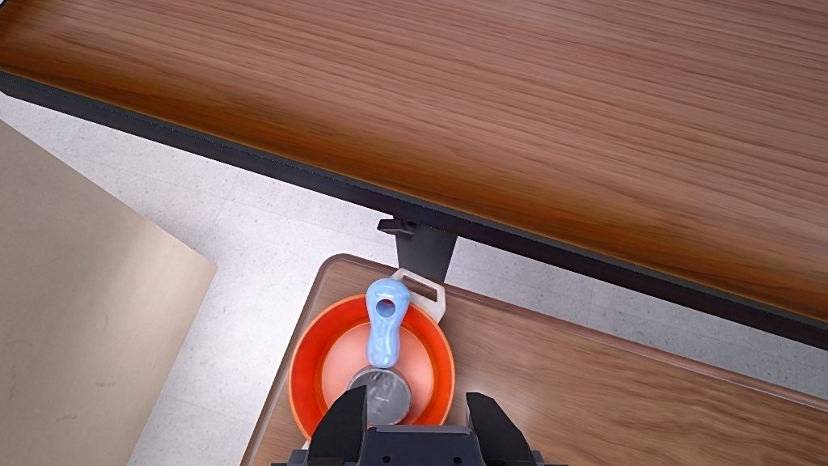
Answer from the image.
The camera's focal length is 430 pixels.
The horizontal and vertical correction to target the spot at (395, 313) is 11 mm left and 29 mm up.
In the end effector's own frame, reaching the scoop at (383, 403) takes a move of 19 mm left, 32 mm down and 63 mm forward.
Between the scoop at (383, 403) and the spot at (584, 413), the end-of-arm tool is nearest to the scoop.
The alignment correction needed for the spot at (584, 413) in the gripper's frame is 97 mm right and 40 mm down.
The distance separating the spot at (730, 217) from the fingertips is 160 mm.
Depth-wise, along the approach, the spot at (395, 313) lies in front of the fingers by 41 mm.
